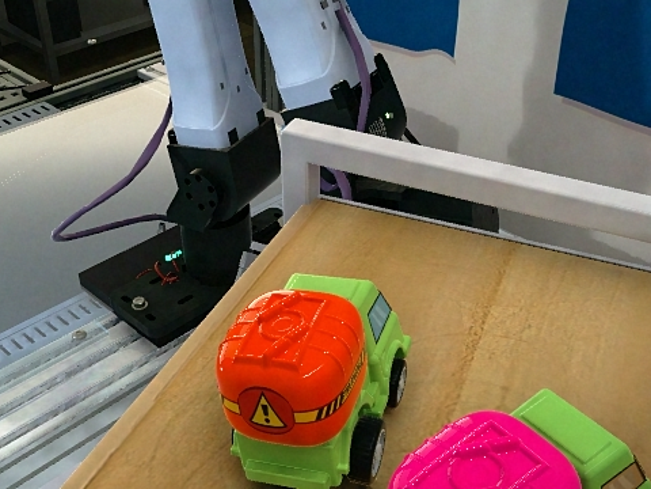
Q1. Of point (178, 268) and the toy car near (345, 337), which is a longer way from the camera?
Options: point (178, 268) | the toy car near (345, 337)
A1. point (178, 268)

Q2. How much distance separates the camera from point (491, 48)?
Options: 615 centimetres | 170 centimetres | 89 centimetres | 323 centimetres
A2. 89 centimetres

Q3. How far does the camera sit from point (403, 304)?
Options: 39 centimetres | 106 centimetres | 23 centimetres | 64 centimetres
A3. 23 centimetres

